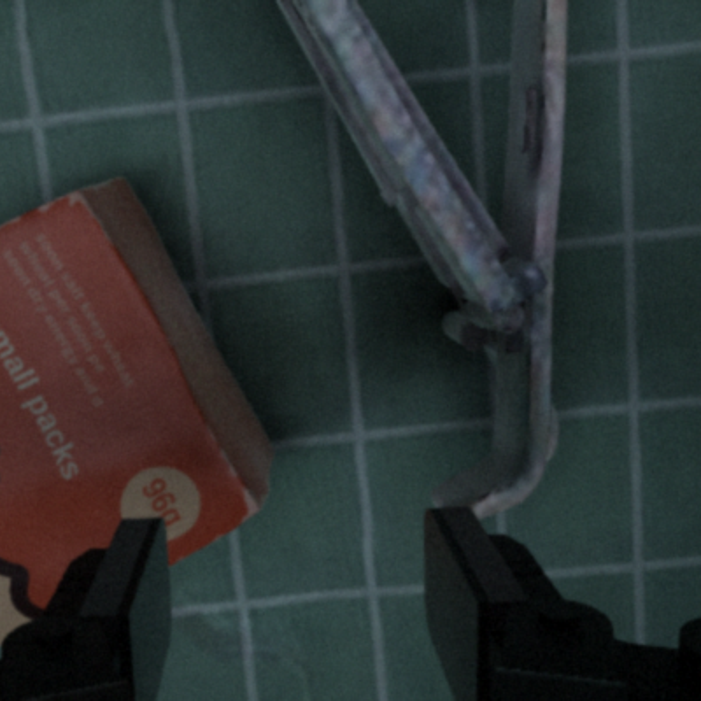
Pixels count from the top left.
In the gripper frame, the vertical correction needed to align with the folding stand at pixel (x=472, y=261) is 4.6 cm up.
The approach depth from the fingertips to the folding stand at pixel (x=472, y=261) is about 5.2 cm.
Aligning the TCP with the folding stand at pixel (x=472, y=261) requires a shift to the right.
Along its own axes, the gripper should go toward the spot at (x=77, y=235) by 4.6 cm to the left and 5.1 cm up.
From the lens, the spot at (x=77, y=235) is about 20.2 cm away.
